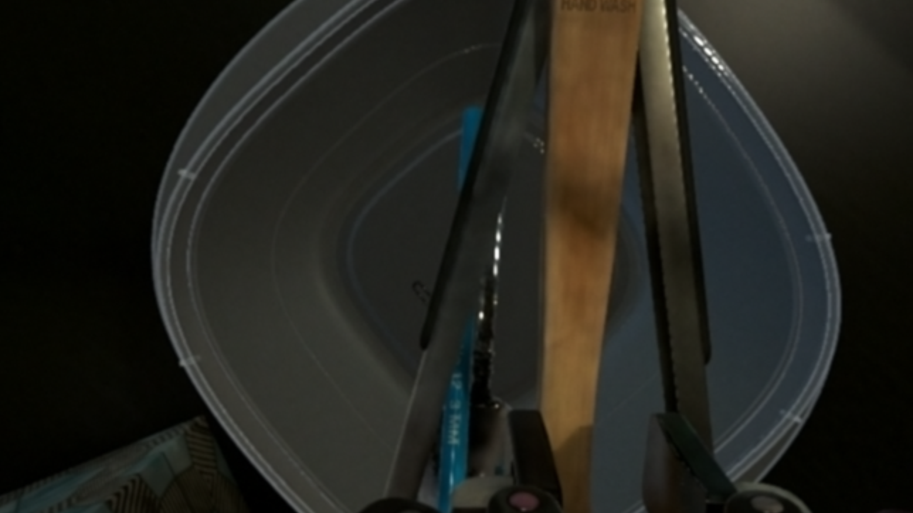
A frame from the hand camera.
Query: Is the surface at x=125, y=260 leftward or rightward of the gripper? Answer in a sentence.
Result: Pretty sure it's left.
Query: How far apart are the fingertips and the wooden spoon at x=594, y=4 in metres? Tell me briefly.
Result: approx 0.097 m
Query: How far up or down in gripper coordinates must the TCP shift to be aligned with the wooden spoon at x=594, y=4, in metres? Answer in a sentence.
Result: Go 0.094 m up.
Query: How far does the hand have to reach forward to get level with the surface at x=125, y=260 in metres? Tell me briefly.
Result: 0.123 m.
